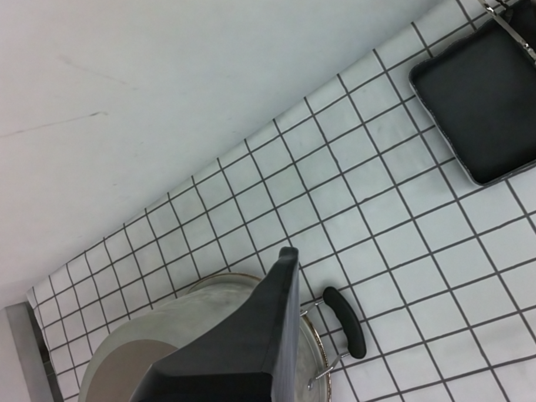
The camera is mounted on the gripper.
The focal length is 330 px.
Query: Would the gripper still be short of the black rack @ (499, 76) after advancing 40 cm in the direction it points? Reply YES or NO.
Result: NO.
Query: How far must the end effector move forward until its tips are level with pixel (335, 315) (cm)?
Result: Approx. 19.7 cm.
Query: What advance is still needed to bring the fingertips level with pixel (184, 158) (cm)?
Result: Approx. 28.3 cm.
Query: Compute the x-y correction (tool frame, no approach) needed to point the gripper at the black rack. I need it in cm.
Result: Right: 14.7 cm / up: 6.1 cm.
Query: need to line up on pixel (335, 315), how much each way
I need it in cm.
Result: Left: 1.1 cm / down: 19.0 cm.
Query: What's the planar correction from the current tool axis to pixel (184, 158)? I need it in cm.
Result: Left: 19.0 cm / down: 3.5 cm.
